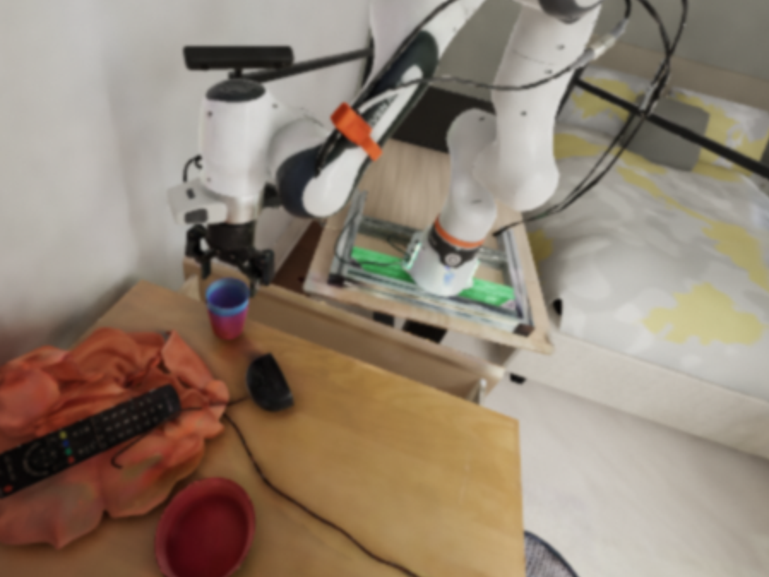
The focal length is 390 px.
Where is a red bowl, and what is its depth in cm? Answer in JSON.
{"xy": [206, 524], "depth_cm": 53.1}
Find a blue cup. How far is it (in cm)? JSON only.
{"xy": [228, 297], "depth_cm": 75.9}
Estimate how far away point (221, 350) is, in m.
0.737
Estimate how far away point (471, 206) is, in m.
0.801
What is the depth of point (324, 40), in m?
1.484
